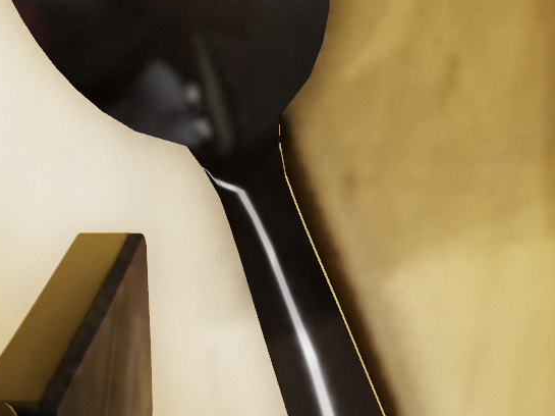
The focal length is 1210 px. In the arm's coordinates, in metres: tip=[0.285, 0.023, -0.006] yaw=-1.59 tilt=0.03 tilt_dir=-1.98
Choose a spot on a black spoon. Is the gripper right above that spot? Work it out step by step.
Black spoon: pixel (207, 0)
Where the gripper would land: (355, 267)
Offset right in the image ≈ -0.017 m
Offset up in the image ≈ 0.032 m
Image right, in the arm's axes = (cos(yaw), sin(yaw)) = (cos(-1.59), sin(-1.59)) = (-0.019, -1.000)
Image up, in the arm's axes = (-sin(yaw), cos(yaw)) = (1.000, -0.019)
Move = offset right * image right + offset up * image up = -0.017 * (-0.019, -1.000) + 0.032 * (1.000, -0.019) = (0.032, 0.016) m
Target = tip + move = (0.285, 0.023) + (0.032, 0.016) = (0.317, 0.039) m
Distance to move = sqrt(0.032^2 + 0.016^2) = 0.036 m
Lined up (within 0.02 m)? 0.036 >= 0.02, so no
